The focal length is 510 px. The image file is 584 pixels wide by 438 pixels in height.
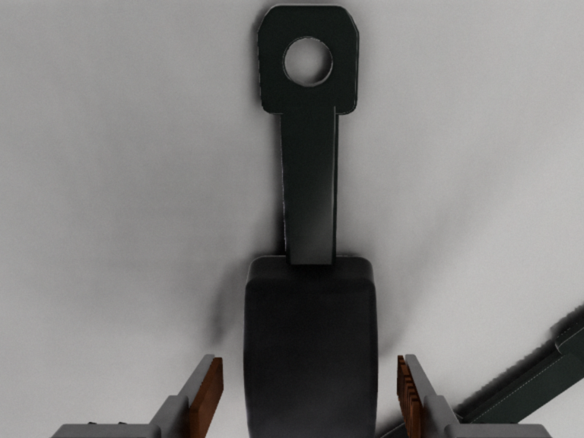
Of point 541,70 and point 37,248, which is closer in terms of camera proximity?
point 541,70

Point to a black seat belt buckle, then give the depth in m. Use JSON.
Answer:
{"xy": [306, 334], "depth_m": 0.174}

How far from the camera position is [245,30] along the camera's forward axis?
6.00 inches

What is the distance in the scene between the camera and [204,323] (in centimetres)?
21.1

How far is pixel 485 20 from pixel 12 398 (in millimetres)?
246

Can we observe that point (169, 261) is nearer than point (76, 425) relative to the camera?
No

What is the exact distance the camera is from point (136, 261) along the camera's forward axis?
0.197 meters

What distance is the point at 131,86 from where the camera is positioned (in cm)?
16.3

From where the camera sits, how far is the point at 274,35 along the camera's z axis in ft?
0.476

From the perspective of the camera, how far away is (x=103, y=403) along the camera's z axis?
0.780 ft

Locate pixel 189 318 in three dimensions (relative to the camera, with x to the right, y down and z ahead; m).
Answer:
(-0.041, 0.040, 0.210)

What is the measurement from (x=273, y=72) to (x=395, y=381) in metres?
0.144

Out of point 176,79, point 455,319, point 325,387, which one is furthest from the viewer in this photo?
point 455,319

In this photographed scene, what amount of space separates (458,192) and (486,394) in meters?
0.104

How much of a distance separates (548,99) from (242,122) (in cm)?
9.8

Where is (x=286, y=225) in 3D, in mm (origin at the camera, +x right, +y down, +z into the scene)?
(-2, 2, 174)

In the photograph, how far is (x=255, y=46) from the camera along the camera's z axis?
0.507 feet

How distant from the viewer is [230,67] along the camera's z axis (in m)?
0.158
